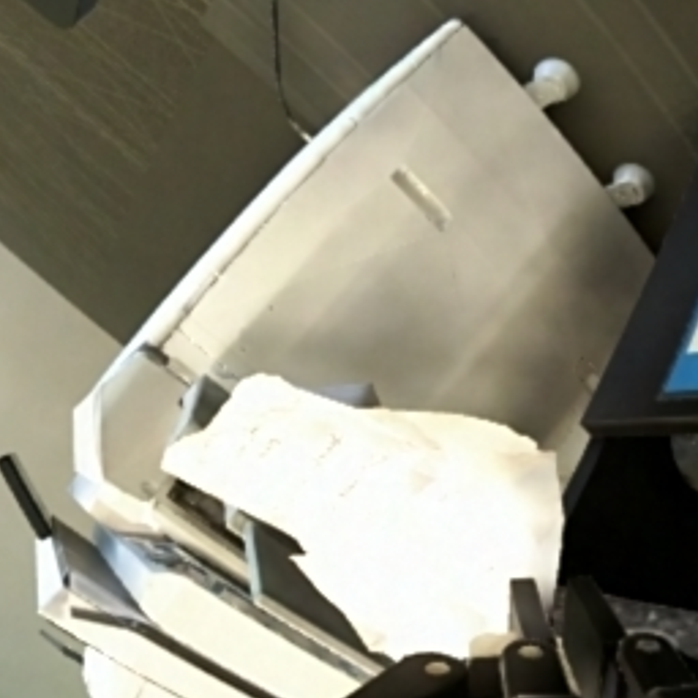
> Estimate how far from the lens the surface at 522,669 is. I need it in centimetres. Answer in JSON.
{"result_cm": 10.5}
> Depth to the surface at 623,230, please. I need it in centimetres. Answer in JSON.
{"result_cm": 109.3}
> So how far away from us is the surface at 467,88 in this picture? I need it in centimetres. Answer in JSON.
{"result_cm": 95.4}
> How far is the surface at 549,595 from me, looking through this camera? I need it in centimetres. Answer in JSON.
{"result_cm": 14.5}
> What's the distance from my viewpoint to the surface at 513,582? I need it in centimetres. Answer in JSON.
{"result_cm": 15.1}
> The surface at 164,118 is further than the surface at 617,691 by how much? I need it in centimetres. Answer in JSON.
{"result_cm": 167.8}
> How far is the surface at 623,230 located from the surface at 467,88? I need it in centimetres. Answer in JSON.
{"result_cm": 38.8}
